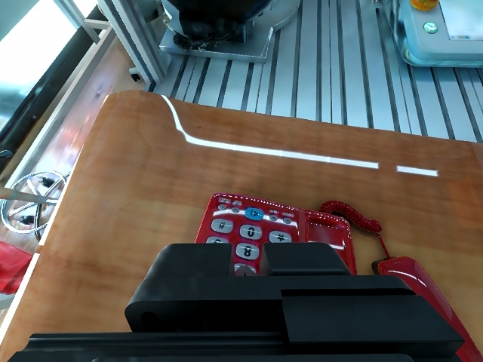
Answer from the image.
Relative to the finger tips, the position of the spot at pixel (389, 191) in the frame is higher.
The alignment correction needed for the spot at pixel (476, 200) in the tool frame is 31.1 cm to the right and 1.6 cm up.
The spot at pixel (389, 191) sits 22.4 cm from the gripper's fingertips.
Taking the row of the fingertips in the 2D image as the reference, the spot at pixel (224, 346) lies below it.
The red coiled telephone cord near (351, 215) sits 15.1 cm from the gripper's fingertips.
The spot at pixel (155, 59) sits 32.9 cm from the gripper's fingertips.
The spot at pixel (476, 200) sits 32.4 cm from the gripper's fingertips.
